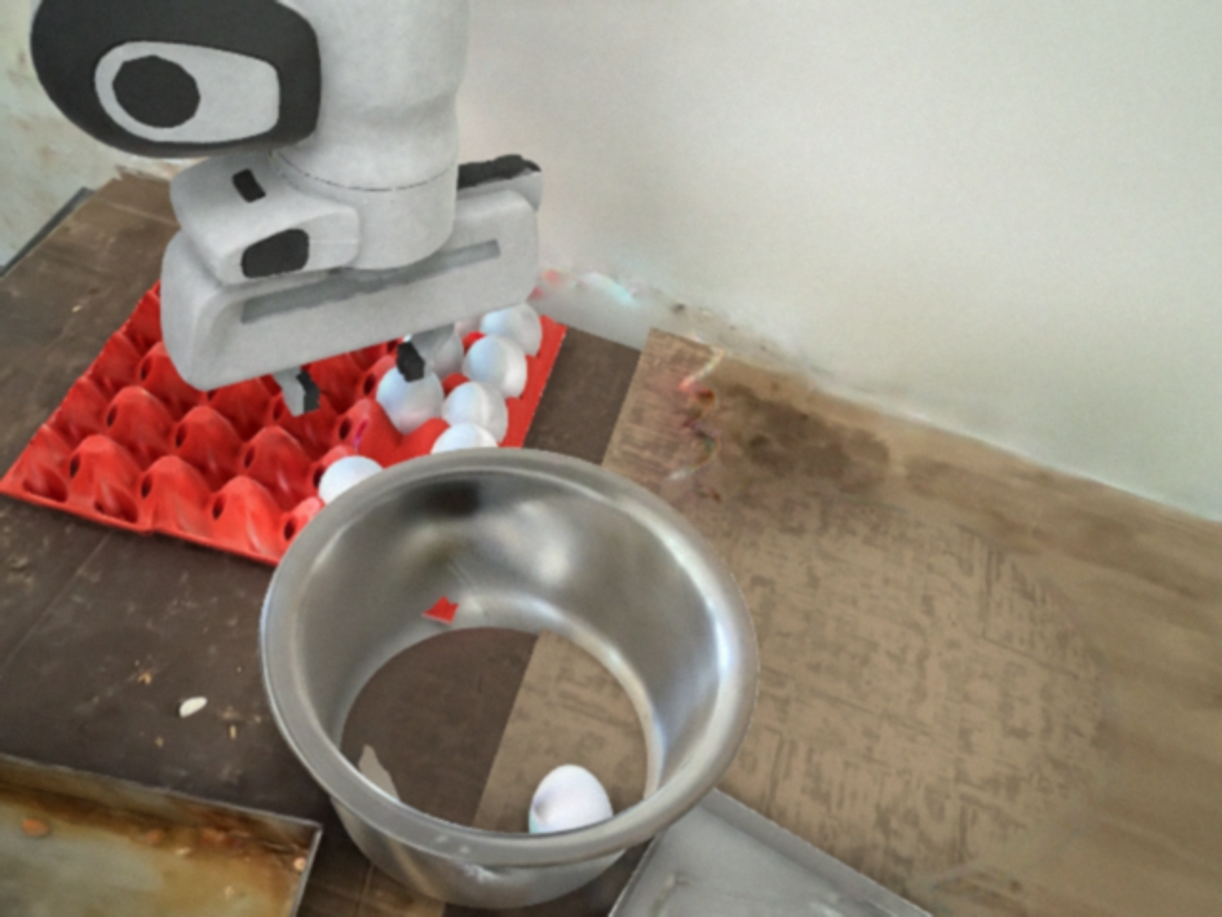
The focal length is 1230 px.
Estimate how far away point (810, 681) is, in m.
0.779
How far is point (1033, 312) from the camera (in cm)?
88.0
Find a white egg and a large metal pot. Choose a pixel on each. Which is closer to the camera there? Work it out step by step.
White egg: at (505, 363), depth ≈ 83.6 cm
Large metal pot: at (661, 597), depth ≈ 69.6 cm
Depths: 69.6 < 83.6
Closer: large metal pot
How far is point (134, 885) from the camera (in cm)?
62.0
